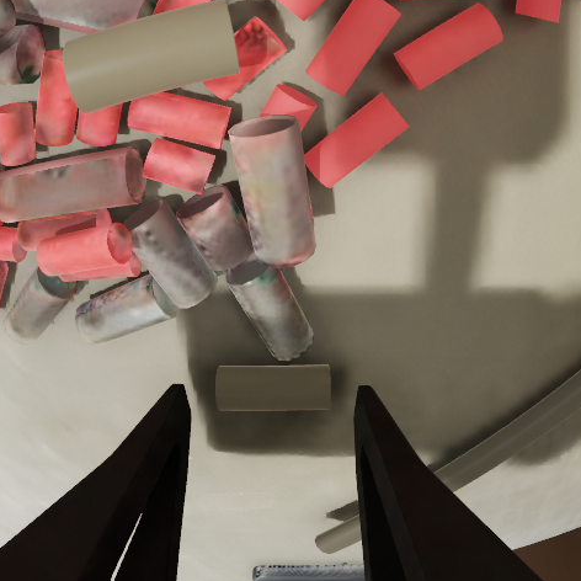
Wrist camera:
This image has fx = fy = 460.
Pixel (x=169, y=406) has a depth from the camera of 0.101 m.
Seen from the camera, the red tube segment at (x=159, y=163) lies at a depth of 0.079 m.
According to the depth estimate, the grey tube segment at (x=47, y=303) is 0.095 m from the camera.
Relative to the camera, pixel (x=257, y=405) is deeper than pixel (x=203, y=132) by 0.039 m.
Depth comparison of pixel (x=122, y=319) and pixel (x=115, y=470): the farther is pixel (x=122, y=319).
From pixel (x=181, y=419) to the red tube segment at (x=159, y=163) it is 0.064 m.
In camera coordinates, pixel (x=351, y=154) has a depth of 0.078 m.
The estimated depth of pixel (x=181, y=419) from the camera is 0.110 m.
